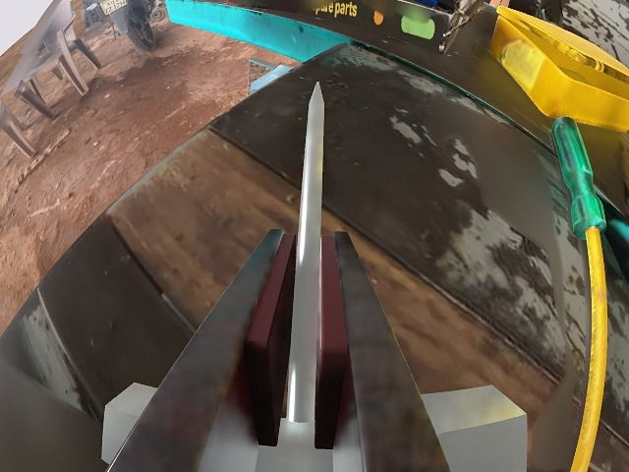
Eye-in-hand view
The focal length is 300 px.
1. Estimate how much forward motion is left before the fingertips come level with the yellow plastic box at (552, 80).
121 millimetres
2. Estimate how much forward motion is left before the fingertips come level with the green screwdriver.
78 millimetres
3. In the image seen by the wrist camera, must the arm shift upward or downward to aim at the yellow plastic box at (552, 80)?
up
